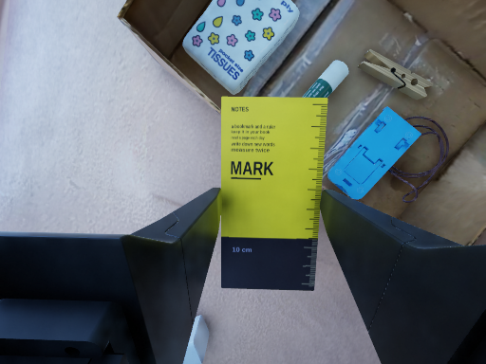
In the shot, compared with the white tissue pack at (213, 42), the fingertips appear lower.
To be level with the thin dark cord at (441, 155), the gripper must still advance 3.7 in.
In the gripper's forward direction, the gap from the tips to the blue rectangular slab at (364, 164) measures 3.4 in.
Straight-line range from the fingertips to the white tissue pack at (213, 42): 5.2 in.
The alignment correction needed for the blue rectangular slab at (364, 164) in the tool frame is 3.6 in right and 0.5 in down.
